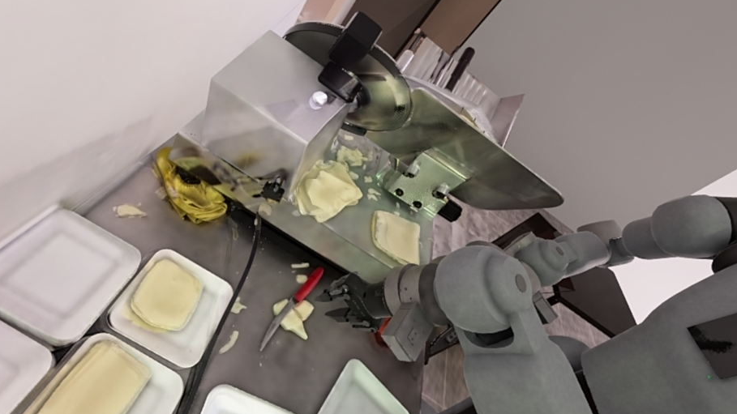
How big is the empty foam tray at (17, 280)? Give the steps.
Real size ~ 15.5 cm
Edges: (23, 321), (83, 217)
Apparent size = sqrt((83 - 23)**2 + (321 - 217)**2) = 120 px
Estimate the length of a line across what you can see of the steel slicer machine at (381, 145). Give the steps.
Real size ~ 36.5 cm
Edges: (296, 238), (431, 93)
Apparent size = sqrt((431 - 296)**2 + (238 - 93)**2) = 198 px
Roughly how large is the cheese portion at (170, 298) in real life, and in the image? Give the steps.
Real size ~ 9.3 cm
Edges: (141, 281), (193, 312)
Apparent size = sqrt((193 - 141)**2 + (312 - 281)**2) = 61 px
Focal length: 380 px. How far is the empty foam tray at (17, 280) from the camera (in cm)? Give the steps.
Depth = focal length * real size / apparent size = 380 * 15.5 / 120 = 49.1 cm
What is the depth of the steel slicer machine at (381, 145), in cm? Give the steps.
Depth = focal length * real size / apparent size = 380 * 36.5 / 198 = 70.1 cm
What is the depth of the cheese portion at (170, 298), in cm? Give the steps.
Depth = focal length * real size / apparent size = 380 * 9.3 / 61 = 57.9 cm
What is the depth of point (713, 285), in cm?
55.7
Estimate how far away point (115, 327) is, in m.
0.518
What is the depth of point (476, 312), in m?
0.391
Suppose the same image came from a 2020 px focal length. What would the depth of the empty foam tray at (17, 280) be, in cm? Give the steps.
Depth = focal length * real size / apparent size = 2020 * 15.5 / 120 = 260.9 cm
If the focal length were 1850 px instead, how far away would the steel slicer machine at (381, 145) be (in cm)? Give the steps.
Depth = focal length * real size / apparent size = 1850 * 36.5 / 198 = 341.0 cm
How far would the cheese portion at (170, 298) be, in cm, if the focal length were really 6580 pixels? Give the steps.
Depth = focal length * real size / apparent size = 6580 * 9.3 / 61 = 1003.2 cm
